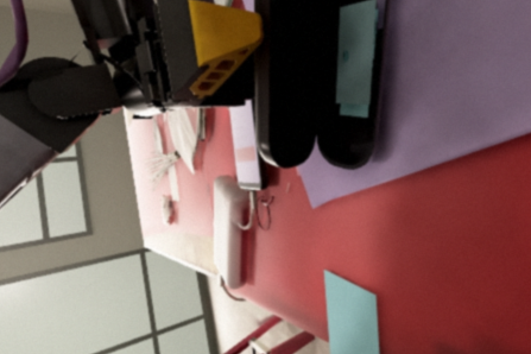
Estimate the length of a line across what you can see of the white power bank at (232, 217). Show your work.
True size ≈ 15.8 cm
Edges: (232, 177), (232, 289)
Size in the image = 289 − 177 = 112 px
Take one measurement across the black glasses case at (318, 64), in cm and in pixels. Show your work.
True size ≈ 7.6 cm
Edges: (254, 64), (384, 64)
Size in the image = 384 − 254 = 130 px
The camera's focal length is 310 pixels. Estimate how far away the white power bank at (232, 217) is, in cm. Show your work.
Depth = focal length × true size / size in the image = 310 × 15.8 / 112 = 43.7 cm
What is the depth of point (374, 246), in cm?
22.7
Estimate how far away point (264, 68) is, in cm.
18.0
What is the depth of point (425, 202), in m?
0.186
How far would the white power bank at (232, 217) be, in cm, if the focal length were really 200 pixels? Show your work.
Depth = focal length × true size / size in the image = 200 × 15.8 / 112 = 28.2 cm
